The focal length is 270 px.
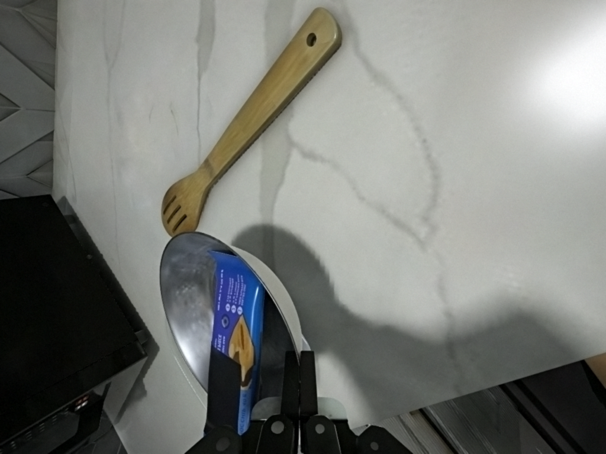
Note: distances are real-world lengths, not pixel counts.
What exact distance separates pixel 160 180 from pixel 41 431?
39.0cm

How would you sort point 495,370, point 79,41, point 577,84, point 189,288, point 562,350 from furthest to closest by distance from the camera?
point 79,41
point 189,288
point 495,370
point 562,350
point 577,84

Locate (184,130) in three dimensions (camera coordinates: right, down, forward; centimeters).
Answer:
(-12.5, -10.1, 28.6)

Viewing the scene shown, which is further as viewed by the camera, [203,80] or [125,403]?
[125,403]

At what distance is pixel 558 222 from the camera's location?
0.14 m

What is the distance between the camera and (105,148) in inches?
15.66

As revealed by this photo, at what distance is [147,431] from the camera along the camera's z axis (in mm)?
621

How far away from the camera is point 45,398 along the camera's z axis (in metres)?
0.34

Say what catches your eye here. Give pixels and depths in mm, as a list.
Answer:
- wooden utensil (304, 56): 181 mm

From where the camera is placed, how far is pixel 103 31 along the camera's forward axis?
32.6 cm

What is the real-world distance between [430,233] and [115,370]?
0.47 meters

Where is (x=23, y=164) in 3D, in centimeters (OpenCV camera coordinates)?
(-51.7, -11.7, 50.4)

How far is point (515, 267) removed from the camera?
150mm

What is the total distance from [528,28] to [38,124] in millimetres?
663

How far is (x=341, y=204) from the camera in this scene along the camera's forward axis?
202mm

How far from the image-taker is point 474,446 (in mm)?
675

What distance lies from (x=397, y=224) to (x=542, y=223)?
0.07 m

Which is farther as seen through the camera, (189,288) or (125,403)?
(125,403)
